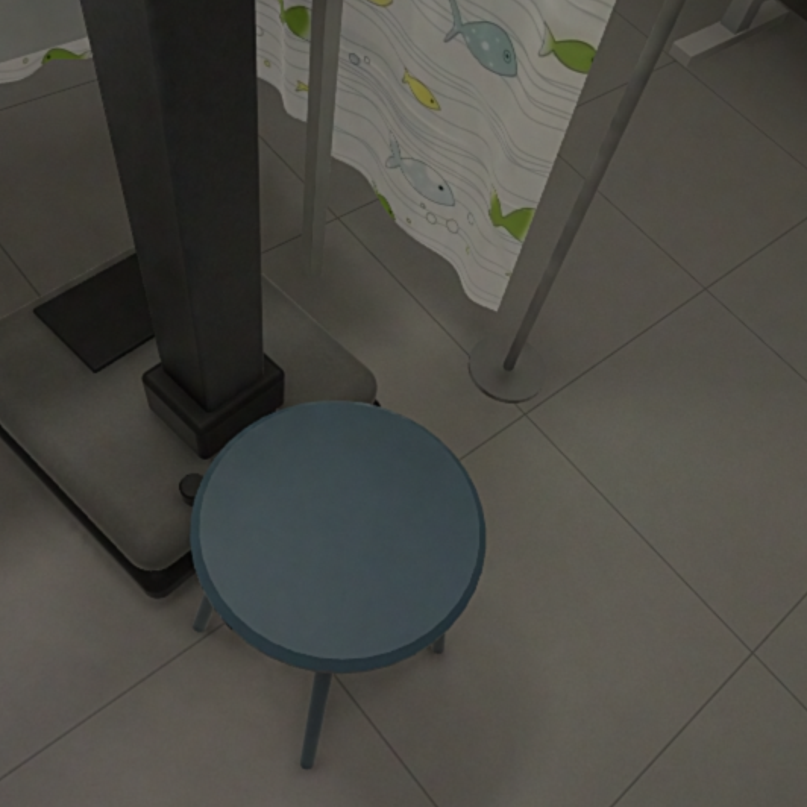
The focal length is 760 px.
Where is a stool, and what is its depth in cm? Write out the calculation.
Position in the image: (376, 530)
Edges: (236, 634), (447, 447)
Size in the image = sqrt((447 - 236)**2 + (634 - 447)**2) = 282 px
True size ~ 31.2 cm
Distance = focal length * true size / size in the image = 760 * 31.2 / 282 = 84.1 cm
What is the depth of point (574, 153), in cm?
189.0
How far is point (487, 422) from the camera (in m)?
1.474
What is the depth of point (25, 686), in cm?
111.0
